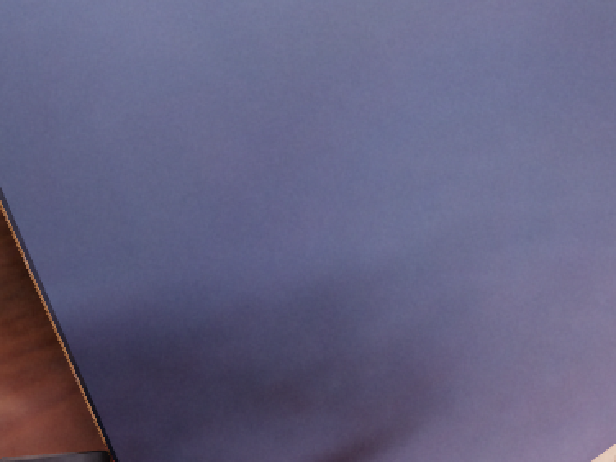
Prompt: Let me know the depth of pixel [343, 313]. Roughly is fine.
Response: Roughly 17 centimetres.

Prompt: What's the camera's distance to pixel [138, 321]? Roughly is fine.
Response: Roughly 14 centimetres.

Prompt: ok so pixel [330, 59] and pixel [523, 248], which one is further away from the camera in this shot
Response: Pixel [523, 248].

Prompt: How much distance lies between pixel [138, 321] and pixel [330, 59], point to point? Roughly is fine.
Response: Roughly 6 centimetres.

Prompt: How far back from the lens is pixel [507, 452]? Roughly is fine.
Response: Roughly 23 centimetres.

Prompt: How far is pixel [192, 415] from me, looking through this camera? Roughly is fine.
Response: Roughly 16 centimetres.

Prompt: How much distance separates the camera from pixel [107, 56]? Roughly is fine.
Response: Roughly 12 centimetres.

